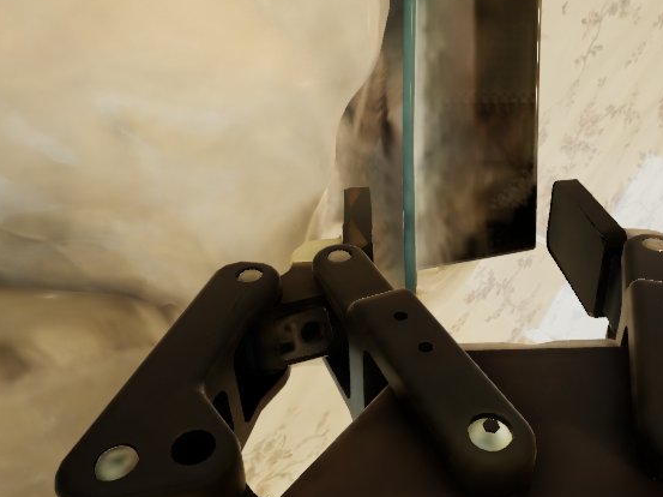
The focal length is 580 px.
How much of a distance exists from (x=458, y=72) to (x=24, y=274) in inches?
6.40

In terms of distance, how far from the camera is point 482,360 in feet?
0.309

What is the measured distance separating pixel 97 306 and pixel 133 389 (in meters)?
0.117

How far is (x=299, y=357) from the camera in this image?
12.3cm

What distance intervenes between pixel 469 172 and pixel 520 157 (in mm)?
15

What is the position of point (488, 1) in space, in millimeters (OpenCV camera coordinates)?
(44, -69, 158)

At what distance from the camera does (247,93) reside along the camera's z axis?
15.4 centimetres

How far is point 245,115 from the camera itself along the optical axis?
156 mm

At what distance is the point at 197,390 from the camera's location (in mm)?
89

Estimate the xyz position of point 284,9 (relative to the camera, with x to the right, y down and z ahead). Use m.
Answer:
(-0.013, -0.066, 0.158)

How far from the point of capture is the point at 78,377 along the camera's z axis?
0.540 feet

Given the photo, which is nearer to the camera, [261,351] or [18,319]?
[261,351]

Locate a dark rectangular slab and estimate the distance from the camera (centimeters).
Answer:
(495,143), 16.5 centimeters

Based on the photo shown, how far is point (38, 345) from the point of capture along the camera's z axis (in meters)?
0.170

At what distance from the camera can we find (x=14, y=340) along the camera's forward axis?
0.170m

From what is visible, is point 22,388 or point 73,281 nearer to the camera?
point 22,388

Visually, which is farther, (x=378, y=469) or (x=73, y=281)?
(x=73, y=281)

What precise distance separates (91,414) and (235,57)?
10.6 centimetres
